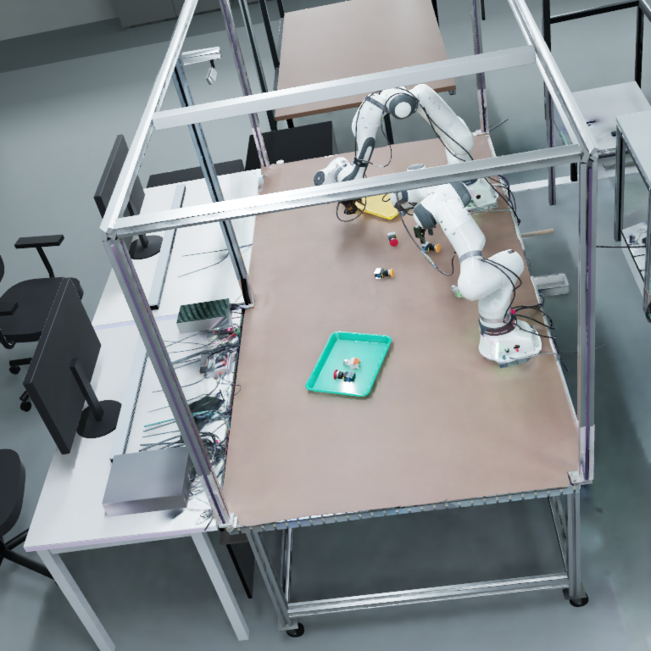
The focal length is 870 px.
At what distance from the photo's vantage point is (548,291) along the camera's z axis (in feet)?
14.977

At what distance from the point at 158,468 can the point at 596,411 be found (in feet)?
6.599

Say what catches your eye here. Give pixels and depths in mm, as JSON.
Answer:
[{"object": "green tray", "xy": [366, 376], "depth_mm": 3251}]

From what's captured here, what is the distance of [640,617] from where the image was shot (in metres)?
3.114

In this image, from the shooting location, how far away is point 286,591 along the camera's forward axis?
326.4 cm

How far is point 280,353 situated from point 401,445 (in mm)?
725

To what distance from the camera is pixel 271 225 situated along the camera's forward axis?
165.73 inches

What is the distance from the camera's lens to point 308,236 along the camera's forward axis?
4079 mm

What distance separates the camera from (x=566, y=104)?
7.139 feet

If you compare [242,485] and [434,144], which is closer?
[242,485]

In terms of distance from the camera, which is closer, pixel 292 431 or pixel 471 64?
pixel 471 64

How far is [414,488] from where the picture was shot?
9.192ft

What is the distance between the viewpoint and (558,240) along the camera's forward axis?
4951 millimetres

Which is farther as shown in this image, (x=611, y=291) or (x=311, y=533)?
(x=611, y=291)

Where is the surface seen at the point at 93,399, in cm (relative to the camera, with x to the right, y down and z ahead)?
(-87.4, 28.0, 328.2)

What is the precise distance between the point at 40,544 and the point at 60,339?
0.712 m

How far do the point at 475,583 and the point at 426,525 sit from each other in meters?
0.486

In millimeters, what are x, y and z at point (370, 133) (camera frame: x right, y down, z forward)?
(189, -817, 3704)
